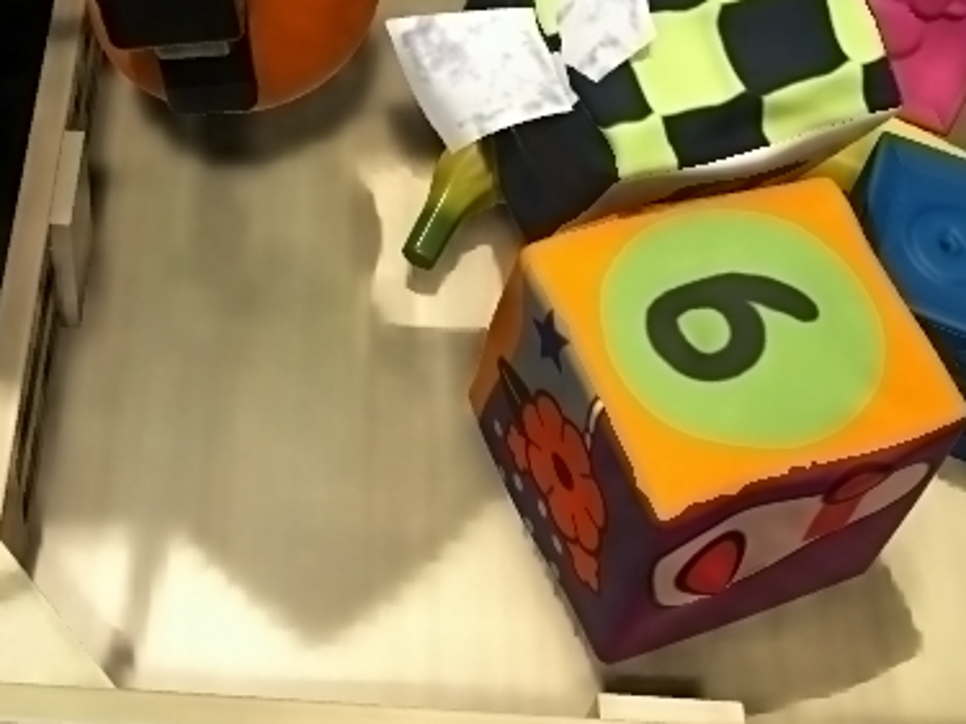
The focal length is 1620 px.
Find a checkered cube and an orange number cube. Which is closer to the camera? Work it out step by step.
Checkered cube: pixel (580, 73), depth ~ 37.2 cm
Orange number cube: pixel (683, 506), depth ~ 32.9 cm
Compare the depths: 32.9 < 37.2
Answer: orange number cube
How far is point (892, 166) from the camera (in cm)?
42.1
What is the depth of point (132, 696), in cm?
32.9
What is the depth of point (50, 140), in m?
0.418
